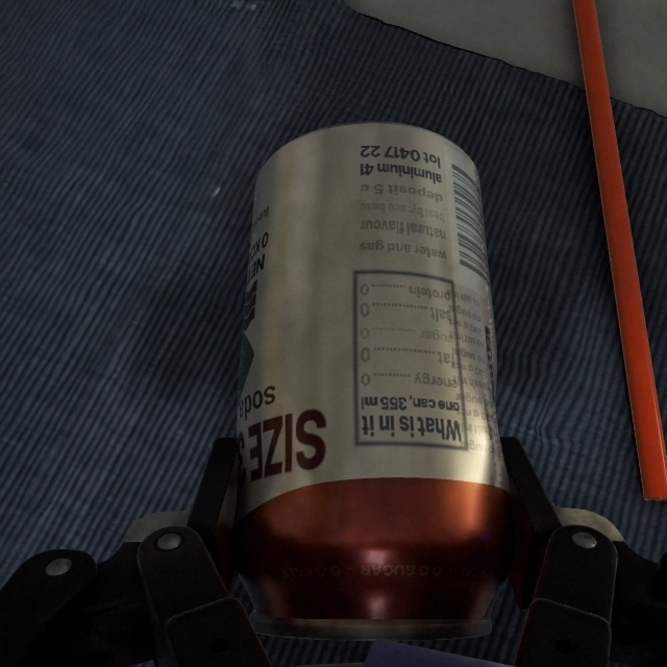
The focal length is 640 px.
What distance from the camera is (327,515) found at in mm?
122

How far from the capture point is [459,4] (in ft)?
0.901

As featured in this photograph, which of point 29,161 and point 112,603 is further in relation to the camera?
point 29,161

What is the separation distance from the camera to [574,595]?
0.346 feet

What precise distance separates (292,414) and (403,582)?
0.040 meters

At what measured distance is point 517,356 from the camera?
21.9 centimetres

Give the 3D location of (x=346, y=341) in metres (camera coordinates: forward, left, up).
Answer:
(0.135, -0.003, -0.002)

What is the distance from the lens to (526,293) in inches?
8.95

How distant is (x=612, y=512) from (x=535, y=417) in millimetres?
37

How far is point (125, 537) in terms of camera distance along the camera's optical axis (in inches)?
5.03

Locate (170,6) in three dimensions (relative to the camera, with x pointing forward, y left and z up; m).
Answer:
(0.272, 0.070, 0.140)

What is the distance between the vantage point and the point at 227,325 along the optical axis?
0.224 meters

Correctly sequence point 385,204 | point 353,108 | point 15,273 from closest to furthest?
point 385,204
point 15,273
point 353,108

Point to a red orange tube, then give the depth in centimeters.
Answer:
(587, 30), 25.6 centimeters

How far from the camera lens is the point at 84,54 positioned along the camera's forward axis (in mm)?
264

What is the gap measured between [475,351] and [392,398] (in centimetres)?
2.5

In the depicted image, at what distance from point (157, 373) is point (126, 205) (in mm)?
68

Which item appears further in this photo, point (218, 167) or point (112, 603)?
point (218, 167)
